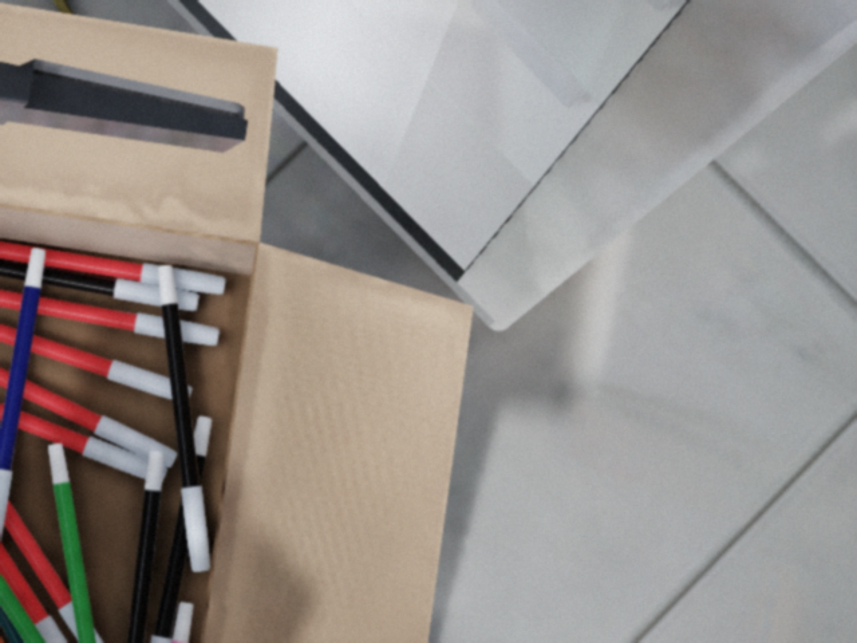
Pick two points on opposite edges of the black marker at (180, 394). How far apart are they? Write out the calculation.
Actual size: about 14.6 cm
Opposite edges: (165, 265), (201, 570)
Apparent size = sqrt((201 - 165)^2 + (570 - 265)^2) = 307 px
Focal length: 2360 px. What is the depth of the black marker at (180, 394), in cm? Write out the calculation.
Distance from the camera = focal length * actual size / apparent size = 2360 * 14.6 / 307 = 112.2 cm
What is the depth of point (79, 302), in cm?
113.3
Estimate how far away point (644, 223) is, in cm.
165.8
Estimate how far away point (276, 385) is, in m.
1.019
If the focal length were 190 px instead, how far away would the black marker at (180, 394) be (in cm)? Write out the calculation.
Distance from the camera = focal length * actual size / apparent size = 190 * 14.6 / 307 = 9.0 cm
